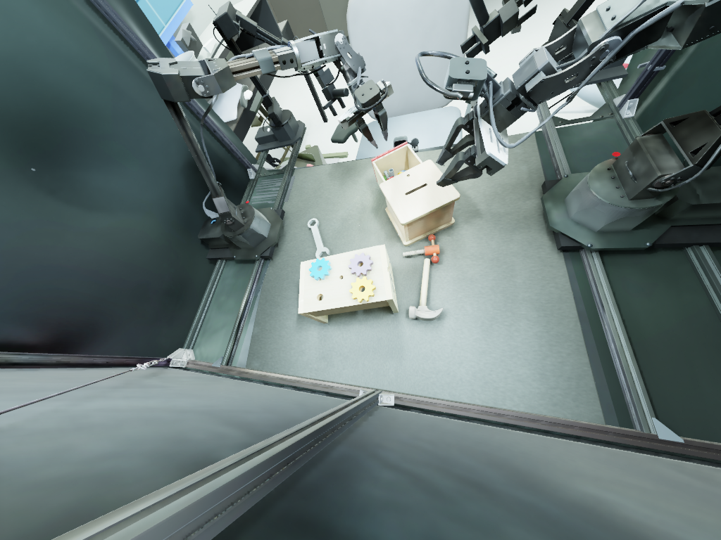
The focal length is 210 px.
Find the real distance, not the image one, between the hammer at x=430, y=314 and the yellow toy gear at x=356, y=290.
1) 18.1cm 2) 9.8cm
1
Find the real distance, not the image one, between the wooden bench at x=316, y=295 and the wooden box at x=426, y=213.
1) 6.9cm 2) 14.7cm 3) 31.2cm
3
Find the real distance, not the image one, between pixel x=491, y=30 and pixel x=565, y=24.
1) 8.9cm 2) 13.3cm 3) 19.8cm 4) 29.6cm
3
Find the real distance, not the image one, between pixel x=307, y=188 and pixel x=634, y=365.
1) 92.6cm 2) 64.5cm 3) 44.9cm 4) 31.3cm
1
Find the real distance, not the image one, between pixel x=527, y=408 and pixel x=404, y=327.
1) 12.9cm 2) 53.4cm 3) 26.2cm
3
